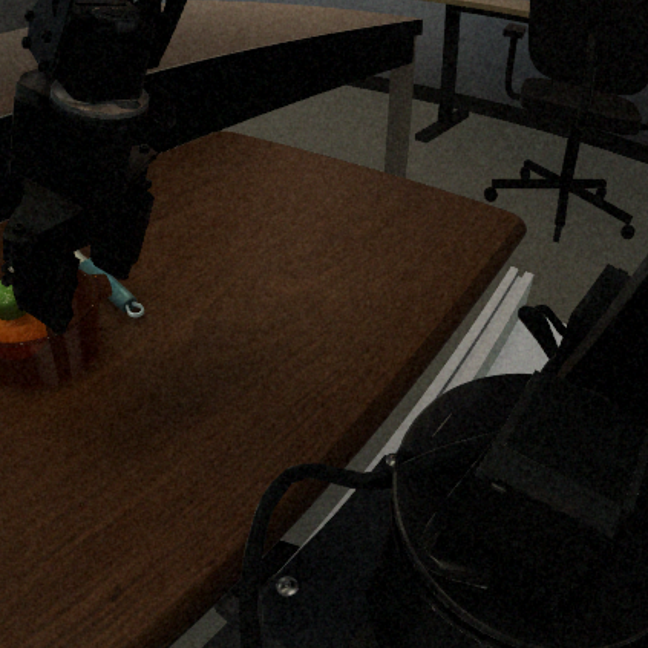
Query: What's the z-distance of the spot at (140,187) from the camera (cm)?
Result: 26.2 centimeters
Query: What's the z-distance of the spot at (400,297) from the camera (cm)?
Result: 41.0 centimeters
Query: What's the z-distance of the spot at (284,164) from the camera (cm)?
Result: 60.0 centimeters
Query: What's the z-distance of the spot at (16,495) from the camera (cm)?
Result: 24.9 centimeters
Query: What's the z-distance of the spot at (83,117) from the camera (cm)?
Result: 18.6 centimeters
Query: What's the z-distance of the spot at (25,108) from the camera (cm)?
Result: 19.6 centimeters
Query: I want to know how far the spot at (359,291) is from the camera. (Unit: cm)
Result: 41.3 centimeters
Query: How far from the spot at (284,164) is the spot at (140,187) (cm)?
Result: 35.7 centimeters
